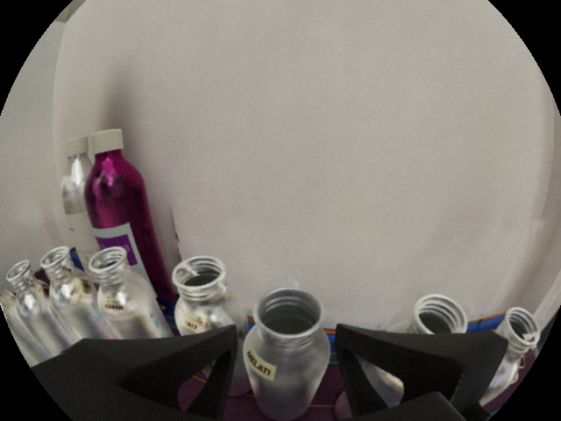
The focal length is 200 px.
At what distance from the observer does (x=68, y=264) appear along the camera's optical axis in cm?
10.3

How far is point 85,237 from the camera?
0.644ft

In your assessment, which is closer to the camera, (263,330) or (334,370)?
(263,330)

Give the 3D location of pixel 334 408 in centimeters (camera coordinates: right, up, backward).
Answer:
(5.3, -19.4, -12.7)

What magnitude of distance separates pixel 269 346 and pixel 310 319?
29 mm

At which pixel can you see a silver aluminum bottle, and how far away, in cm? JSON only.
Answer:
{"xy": [280, 370], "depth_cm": 7.9}

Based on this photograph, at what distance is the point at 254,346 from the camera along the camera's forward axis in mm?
91

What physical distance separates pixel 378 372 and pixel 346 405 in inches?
2.75

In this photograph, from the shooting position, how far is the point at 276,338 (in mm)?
77

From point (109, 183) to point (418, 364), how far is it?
25.6 cm

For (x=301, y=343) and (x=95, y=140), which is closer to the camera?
(x=301, y=343)

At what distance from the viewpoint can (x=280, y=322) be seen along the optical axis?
12.6 centimetres

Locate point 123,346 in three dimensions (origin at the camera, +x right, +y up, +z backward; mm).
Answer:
(-35, -30, -29)

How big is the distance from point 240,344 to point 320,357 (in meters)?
0.061

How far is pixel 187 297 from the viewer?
10.2 centimetres

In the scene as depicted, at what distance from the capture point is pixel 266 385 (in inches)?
3.21

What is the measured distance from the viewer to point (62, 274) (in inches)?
3.70

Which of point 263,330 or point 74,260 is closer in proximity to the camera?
point 263,330
